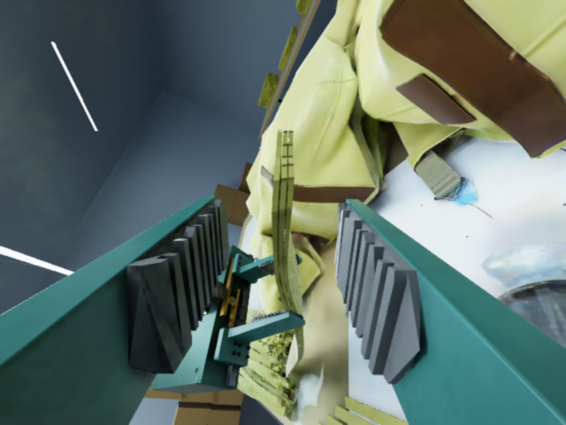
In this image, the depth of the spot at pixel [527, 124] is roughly seventeen centimetres.
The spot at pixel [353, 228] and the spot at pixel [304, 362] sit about fifty-eight centimetres from each other.
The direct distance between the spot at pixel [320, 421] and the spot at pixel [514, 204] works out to forty-seven centimetres.
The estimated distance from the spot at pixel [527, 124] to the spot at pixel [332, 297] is forty-one centimetres.
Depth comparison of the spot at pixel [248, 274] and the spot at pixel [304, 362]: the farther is the spot at pixel [304, 362].
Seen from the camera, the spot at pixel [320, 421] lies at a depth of forty-one centimetres.
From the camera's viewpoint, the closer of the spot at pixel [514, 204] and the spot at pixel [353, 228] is the spot at pixel [353, 228].
